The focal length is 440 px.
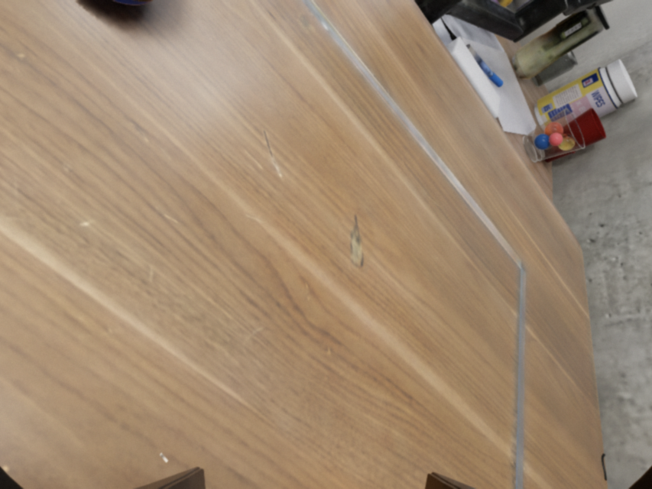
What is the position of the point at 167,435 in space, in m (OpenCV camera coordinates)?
(-0.078, 0.093, 0.218)

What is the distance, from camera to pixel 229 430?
0.241m

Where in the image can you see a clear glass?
(553, 144)

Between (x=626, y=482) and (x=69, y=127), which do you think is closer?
(x=69, y=127)

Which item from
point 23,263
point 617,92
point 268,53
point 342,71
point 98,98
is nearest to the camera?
point 23,263

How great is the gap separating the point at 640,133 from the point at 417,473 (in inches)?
39.23

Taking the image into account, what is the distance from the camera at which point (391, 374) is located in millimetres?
348

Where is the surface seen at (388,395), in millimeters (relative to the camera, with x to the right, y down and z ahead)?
(48, 115, 338)

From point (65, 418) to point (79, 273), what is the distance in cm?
6.5

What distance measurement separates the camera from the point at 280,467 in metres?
0.255

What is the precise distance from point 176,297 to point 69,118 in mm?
110

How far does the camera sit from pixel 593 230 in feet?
2.896

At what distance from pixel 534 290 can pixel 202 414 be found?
1.709 feet

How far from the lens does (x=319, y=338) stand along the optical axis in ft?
1.009

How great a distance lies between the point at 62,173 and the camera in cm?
22.4

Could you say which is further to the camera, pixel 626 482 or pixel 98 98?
pixel 626 482

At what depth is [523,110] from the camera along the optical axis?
1.080 m

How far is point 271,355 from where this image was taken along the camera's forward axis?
27.6 centimetres
